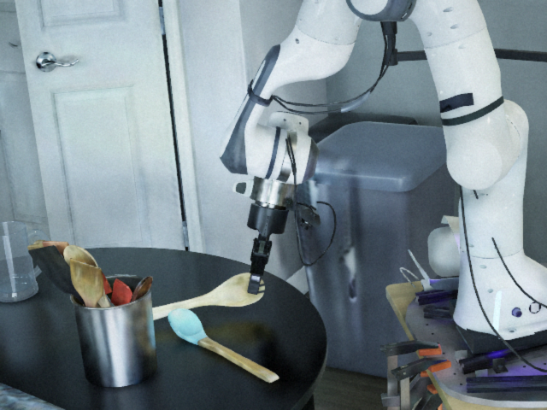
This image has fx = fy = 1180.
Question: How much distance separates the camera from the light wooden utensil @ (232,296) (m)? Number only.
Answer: 2.31

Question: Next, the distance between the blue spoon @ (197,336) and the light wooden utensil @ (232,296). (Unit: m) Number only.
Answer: 0.14

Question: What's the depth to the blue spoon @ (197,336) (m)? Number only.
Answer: 2.21

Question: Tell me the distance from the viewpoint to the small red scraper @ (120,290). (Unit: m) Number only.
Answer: 2.00

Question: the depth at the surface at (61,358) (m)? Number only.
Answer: 2.19

